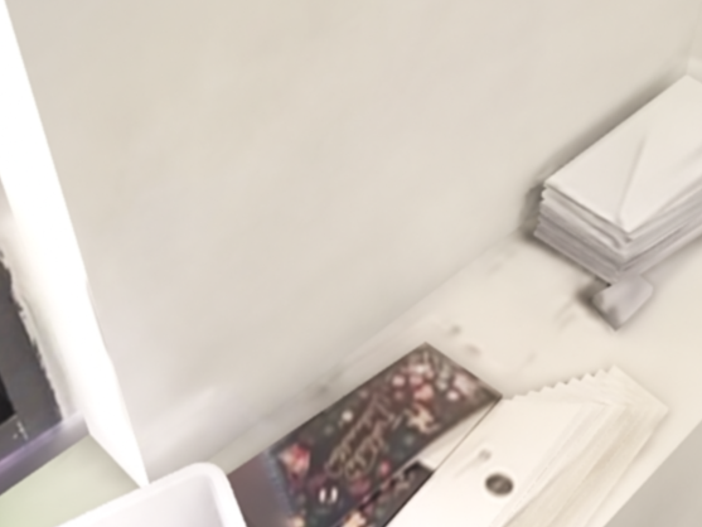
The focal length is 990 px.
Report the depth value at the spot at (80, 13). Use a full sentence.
In camera coordinates, the spot at (80, 13) has a depth of 543 millimetres.
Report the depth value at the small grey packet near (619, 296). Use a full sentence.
In camera coordinates, the small grey packet near (619, 296) has a depth of 961 millimetres.
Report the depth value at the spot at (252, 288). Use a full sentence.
In camera coordinates, the spot at (252, 288) has a depth of 778 millimetres.
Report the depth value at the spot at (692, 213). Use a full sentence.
In camera coordinates, the spot at (692, 213) has a depth of 977 millimetres.
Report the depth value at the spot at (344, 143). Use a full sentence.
In camera coordinates, the spot at (344, 143) has a depth of 772 millimetres.
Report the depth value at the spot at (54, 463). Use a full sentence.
In camera coordinates, the spot at (54, 463) has a depth of 855 millimetres.
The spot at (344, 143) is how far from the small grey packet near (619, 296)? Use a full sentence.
The direct distance between the small grey packet near (619, 296) and the spot at (344, 143) works out to 344 millimetres.
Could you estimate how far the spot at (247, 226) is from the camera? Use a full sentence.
Judging by eye, the spot at (247, 226) is 737 millimetres from the camera.
